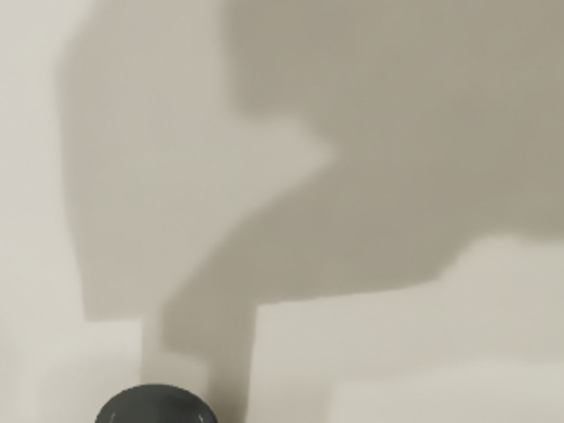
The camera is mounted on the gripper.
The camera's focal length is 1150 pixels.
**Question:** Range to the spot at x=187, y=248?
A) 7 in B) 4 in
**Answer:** B)

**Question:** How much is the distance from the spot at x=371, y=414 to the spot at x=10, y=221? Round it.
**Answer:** 2 in

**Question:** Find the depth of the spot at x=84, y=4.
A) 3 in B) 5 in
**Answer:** A)

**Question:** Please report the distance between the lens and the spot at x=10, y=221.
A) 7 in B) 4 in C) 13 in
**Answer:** B)

